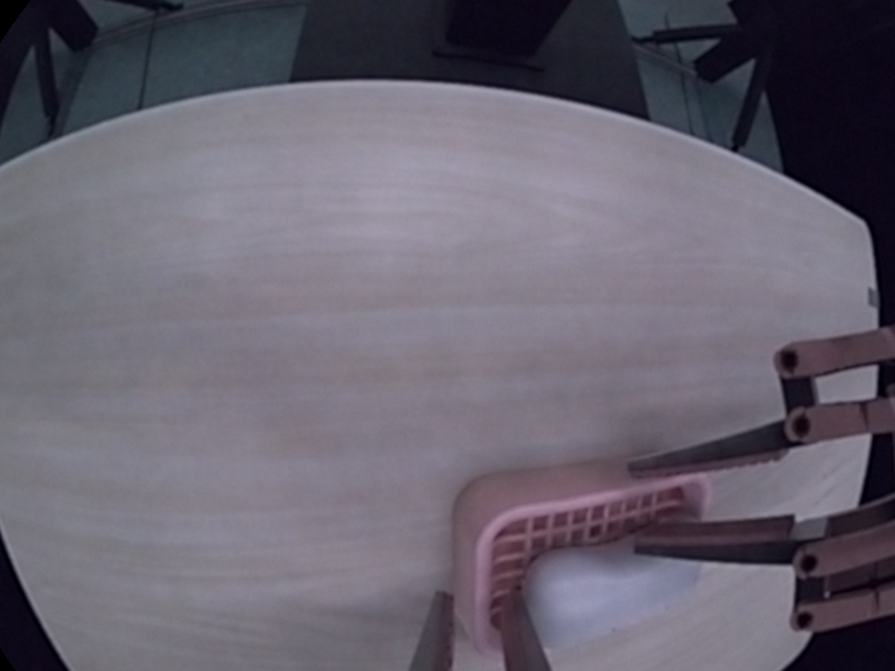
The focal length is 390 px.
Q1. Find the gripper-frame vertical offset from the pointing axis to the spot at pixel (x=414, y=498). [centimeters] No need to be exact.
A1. Up 4 cm

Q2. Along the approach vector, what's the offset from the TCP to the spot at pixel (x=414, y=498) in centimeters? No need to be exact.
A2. 3 cm

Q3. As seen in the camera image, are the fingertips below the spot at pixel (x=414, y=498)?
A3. Yes

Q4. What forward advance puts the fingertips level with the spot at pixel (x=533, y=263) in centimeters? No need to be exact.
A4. 3 cm

